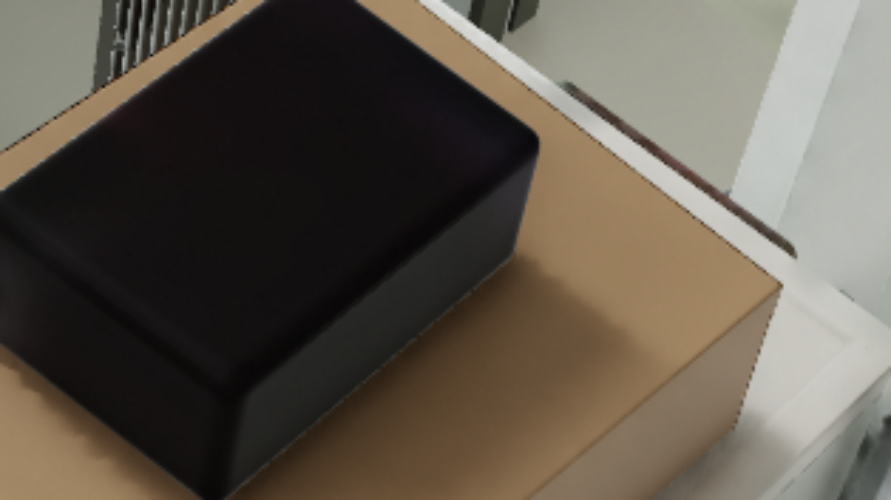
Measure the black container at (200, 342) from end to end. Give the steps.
Real size ≈ 19.1 cm
Edge pixels: (60, 390), (443, 65)
Apparent size = √((443 − 60)² + (390 − 65)²) = 502 px
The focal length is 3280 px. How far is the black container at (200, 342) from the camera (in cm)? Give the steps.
Depth = focal length × real size ÷ apparent size = 3280 × 19.1 ÷ 502 = 124.8 cm
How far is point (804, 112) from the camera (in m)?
1.958
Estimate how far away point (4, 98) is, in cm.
343.1
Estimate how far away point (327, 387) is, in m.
1.215
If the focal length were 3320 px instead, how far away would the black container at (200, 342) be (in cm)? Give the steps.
Depth = focal length × real size ÷ apparent size = 3320 × 19.1 ÷ 502 = 126.3 cm
